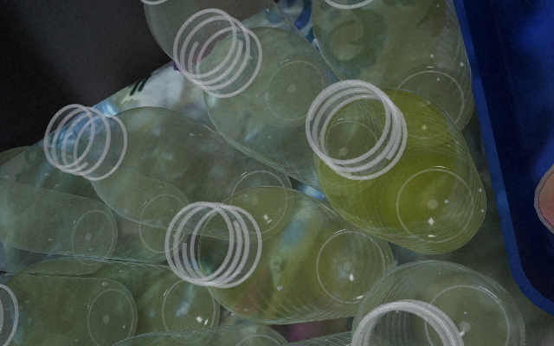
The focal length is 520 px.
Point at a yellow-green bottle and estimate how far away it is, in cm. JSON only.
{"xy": [383, 151], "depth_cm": 16.9}
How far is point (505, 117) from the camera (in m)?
0.308
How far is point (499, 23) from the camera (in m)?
0.333
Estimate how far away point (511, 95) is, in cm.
31.9
